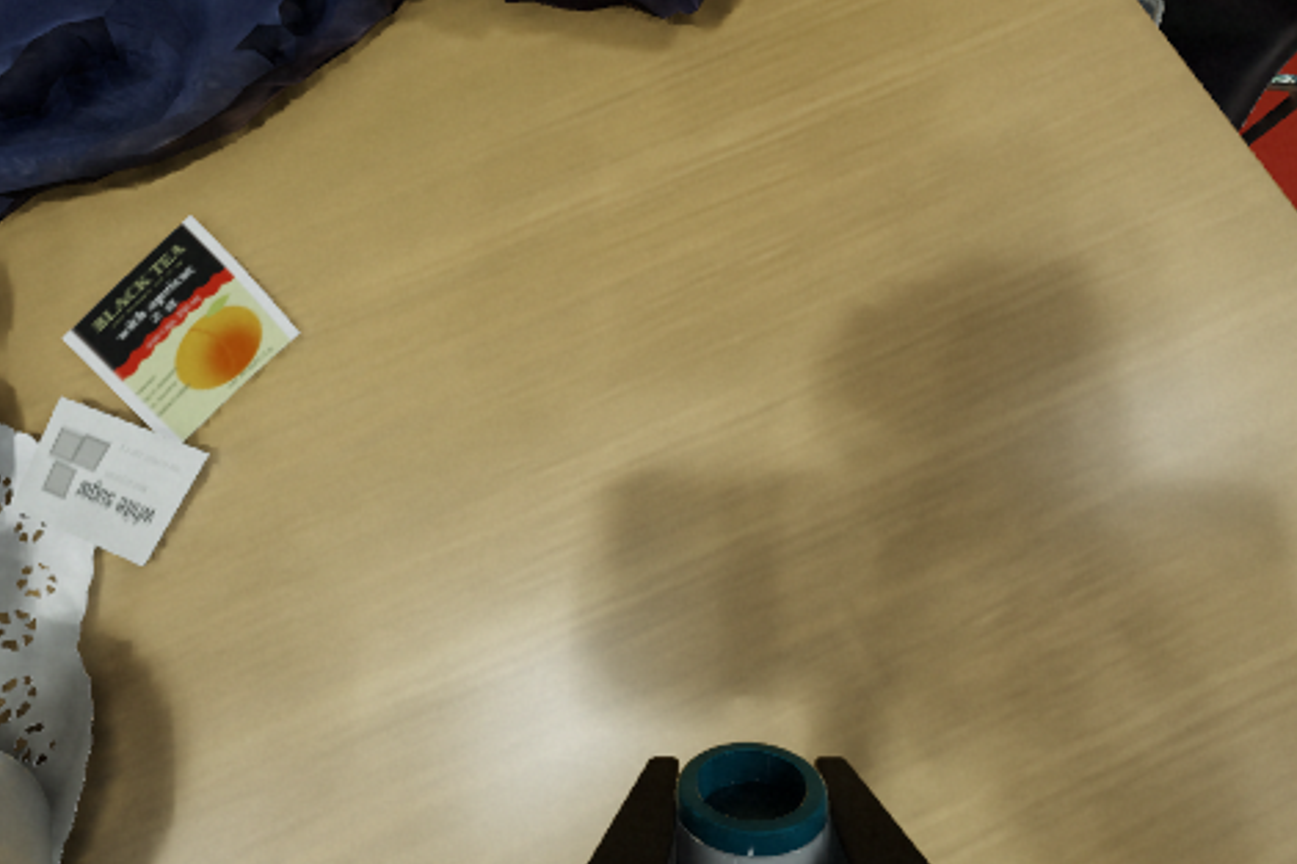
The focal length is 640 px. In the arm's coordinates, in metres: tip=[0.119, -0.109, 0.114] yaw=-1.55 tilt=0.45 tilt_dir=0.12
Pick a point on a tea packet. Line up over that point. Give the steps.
Tea packet: at (150, 357)
Where the gripper would land: (737, 649)
Gap right in the picture ≈ -0.197 m
Gap up in the picture ≈ 0.089 m
Picture right, in the arm's axes = (cos(yaw), sin(yaw)) = (cos(-1.55), sin(-1.55)) = (0.021, -1.000)
Picture up, in the arm's axes = (-sin(yaw), cos(yaw)) = (1.000, 0.021)
Move = gap right × picture right + gap up × picture up = -0.197 × (0.021, -1.000) + 0.089 × (1.000, 0.021) = (0.085, 0.199) m
Target = tip + move = (0.119, -0.109) + (0.085, 0.199) = (0.204, 0.090) m
Distance to move = √(0.085² + 0.199²) = 0.216 m
Lined up before moving (within 0.02 m)? 0.216 ≥ 0.02, so no
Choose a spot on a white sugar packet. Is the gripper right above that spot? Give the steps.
White sugar packet: at (84, 473)
Where the gripper would land: (737, 649)
Gap right in the picture ≈ -0.209 m
Gap up in the picture ≈ 0.050 m
Picture right, in the arm's axes = (cos(yaw), sin(yaw)) = (cos(-1.55), sin(-1.55)) = (0.021, -1.000)
Picture up, in the arm's axes = (-sin(yaw), cos(yaw)) = (1.000, 0.021)
Move = gap right × picture right + gap up × picture up = -0.209 × (0.021, -1.000) + 0.050 × (1.000, 0.021) = (0.046, 0.210) m
Target = tip + move = (0.119, -0.109) + (0.046, 0.210) = (0.165, 0.101) m
Distance to move = √(0.046² + 0.210²) = 0.215 m
Lined up (within 0.02 m)? 0.215 ≥ 0.02, so no
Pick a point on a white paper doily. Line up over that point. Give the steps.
White paper doily: at (59, 641)
Where the gripper would land: (737, 649)
Gap right in the picture ≈ -0.208 m
Gap up in the picture ≈ -0.001 m
Picture right, in the arm's axes = (cos(yaw), sin(yaw)) = (cos(-1.55), sin(-1.55)) = (0.021, -1.000)
Picture up, in the arm's axes = (-sin(yaw), cos(yaw)) = (1.000, 0.021)
Move = gap right × picture right + gap up × picture up = -0.208 × (0.021, -1.000) + (-0.001) × (1.000, 0.021) = (-0.005, 0.208) m
Target = tip + move = (0.119, -0.109) + (-0.005, 0.208) = (0.114, 0.099) m
Distance to move = √((-0.005)² + 0.208²) = 0.208 m
Lined up before moving (within 0.02 m)? 0.208 ≥ 0.02, so no
